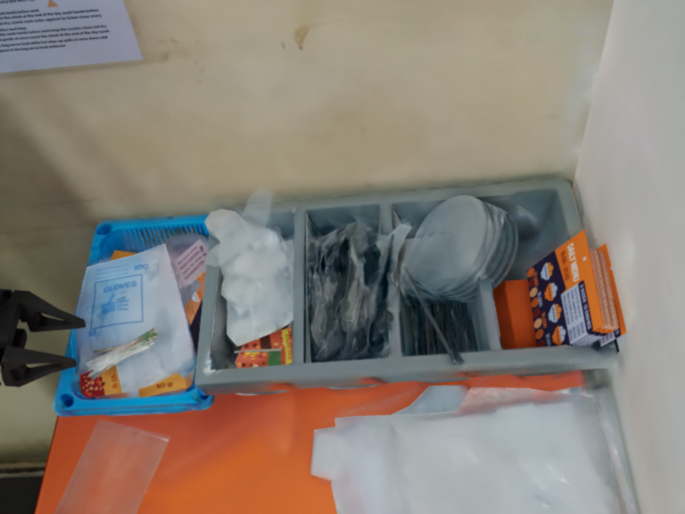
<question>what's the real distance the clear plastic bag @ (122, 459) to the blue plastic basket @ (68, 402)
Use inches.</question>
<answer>approx. 4.0 inches</answer>
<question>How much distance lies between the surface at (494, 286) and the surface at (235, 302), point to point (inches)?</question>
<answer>approx. 13.4 inches</answer>
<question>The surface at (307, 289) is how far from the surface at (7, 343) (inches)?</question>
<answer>approx. 14.4 inches</answer>
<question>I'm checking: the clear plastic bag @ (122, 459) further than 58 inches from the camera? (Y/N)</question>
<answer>N</answer>
